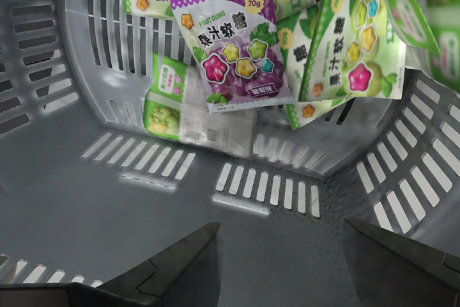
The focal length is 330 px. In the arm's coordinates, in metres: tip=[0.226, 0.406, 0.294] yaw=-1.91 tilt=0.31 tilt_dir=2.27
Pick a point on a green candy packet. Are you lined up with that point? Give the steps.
Green candy packet: pixel (345, 70)
Where the gripper would land: (303, 50)
Gap right in the image: about 0.041 m
Gap up in the image: about -0.014 m
Image right, in the arm's axes = (cos(yaw), sin(yaw)) = (cos(-1.91), sin(-1.91)) = (-0.333, -0.943)
Image up, in the arm's axes = (-sin(yaw), cos(yaw)) = (0.943, -0.333)
Move = gap right * image right + gap up * image up = 0.041 * (-0.333, -0.943) + (-0.014) * (0.943, -0.333) = (-0.027, -0.034) m
Target = tip + move = (0.226, 0.406) + (-0.027, -0.034) = (0.199, 0.372) m
Distance to move = sqrt((-0.027)^2 + (-0.034)^2) = 0.043 m
Lined up (within 0.02 m)? 0.043 >= 0.02, so no
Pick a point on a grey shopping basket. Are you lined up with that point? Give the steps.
Grey shopping basket: pixel (41, 181)
Where the gripper would land: (303, 50)
Gap right in the image: about -0.259 m
Gap up in the image: about -0.104 m
Image right, in the arm's axes = (cos(yaw), sin(yaw)) = (cos(-1.91), sin(-1.91)) = (-0.333, -0.943)
Image up, in the arm's axes = (-sin(yaw), cos(yaw)) = (0.943, -0.333)
Move = gap right * image right + gap up * image up = -0.259 * (-0.333, -0.943) + (-0.104) * (0.943, -0.333) = (-0.012, 0.279) m
Target = tip + move = (0.226, 0.406) + (-0.012, 0.279) = (0.214, 0.685) m
Distance to move = sqrt((-0.012)^2 + 0.279^2) = 0.279 m
Lined up (within 0.02 m)? 0.279 >= 0.02, so no
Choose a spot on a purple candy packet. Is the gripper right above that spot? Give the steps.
Purple candy packet: pixel (243, 29)
Where the gripper would land: (303, 50)
Gap right in the image: about -0.057 m
Gap up in the image: about 0.024 m
Image right, in the arm's axes = (cos(yaw), sin(yaw)) = (cos(-1.91), sin(-1.91)) = (-0.333, -0.943)
Image up, in the arm's axes = (-sin(yaw), cos(yaw)) = (0.943, -0.333)
Move = gap right * image right + gap up * image up = -0.057 * (-0.333, -0.943) + 0.024 * (0.943, -0.333) = (0.042, 0.046) m
Target = tip + move = (0.226, 0.406) + (0.042, 0.046) = (0.268, 0.452) m
Distance to move = sqrt(0.042^2 + 0.046^2) = 0.062 m
Lined up (within 0.02 m)? 0.062 >= 0.02, so no
